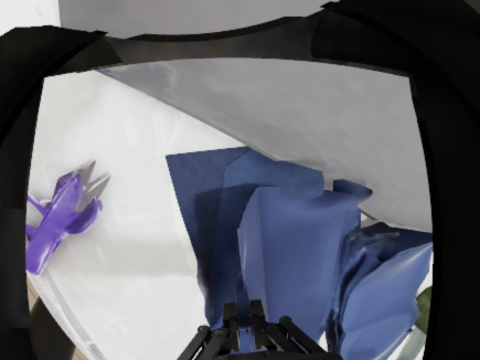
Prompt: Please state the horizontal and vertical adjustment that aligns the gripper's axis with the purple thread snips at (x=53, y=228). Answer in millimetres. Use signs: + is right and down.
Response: [-136, -52]

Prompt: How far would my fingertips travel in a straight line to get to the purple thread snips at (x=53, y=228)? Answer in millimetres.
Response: 146

